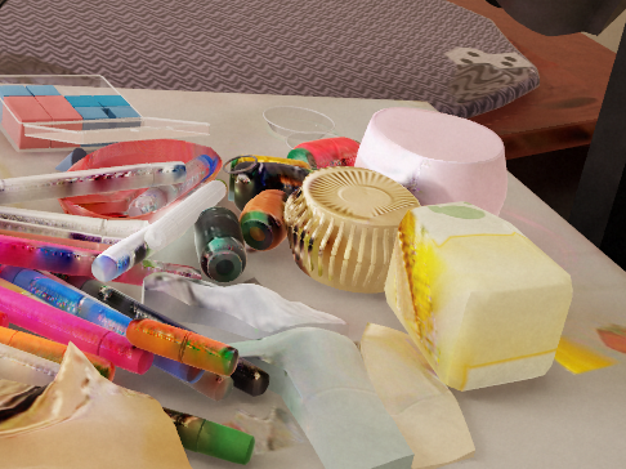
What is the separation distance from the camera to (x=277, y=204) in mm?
702

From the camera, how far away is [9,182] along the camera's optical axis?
2.186 feet

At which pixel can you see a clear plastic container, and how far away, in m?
(130, 130), 0.700 m

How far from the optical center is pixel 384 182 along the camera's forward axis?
0.706 m

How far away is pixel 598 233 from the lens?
116.6cm

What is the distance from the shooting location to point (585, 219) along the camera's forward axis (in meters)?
1.180

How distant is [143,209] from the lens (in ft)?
2.275

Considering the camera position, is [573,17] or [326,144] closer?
[573,17]

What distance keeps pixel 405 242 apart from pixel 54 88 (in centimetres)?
30.5

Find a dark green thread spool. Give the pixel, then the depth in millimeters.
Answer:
[227,253], 642 millimeters

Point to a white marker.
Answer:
[36, 190]

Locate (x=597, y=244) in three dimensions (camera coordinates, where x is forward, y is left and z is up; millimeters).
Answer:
(1168, -268, -9)

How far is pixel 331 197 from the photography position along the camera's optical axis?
2.222 ft

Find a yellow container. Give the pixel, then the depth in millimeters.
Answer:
[465,273], 582 millimeters

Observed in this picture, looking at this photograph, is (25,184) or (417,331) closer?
(417,331)

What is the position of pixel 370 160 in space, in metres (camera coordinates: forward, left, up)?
(0.754, -0.035, 0.045)

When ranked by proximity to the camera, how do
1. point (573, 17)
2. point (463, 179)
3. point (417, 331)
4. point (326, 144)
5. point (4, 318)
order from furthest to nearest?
point (326, 144) > point (463, 179) > point (573, 17) > point (417, 331) > point (4, 318)

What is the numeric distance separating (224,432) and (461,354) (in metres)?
0.131

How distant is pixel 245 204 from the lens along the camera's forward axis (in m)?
0.733

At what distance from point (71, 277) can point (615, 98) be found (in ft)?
2.208

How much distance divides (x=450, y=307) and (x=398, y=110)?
0.792 feet
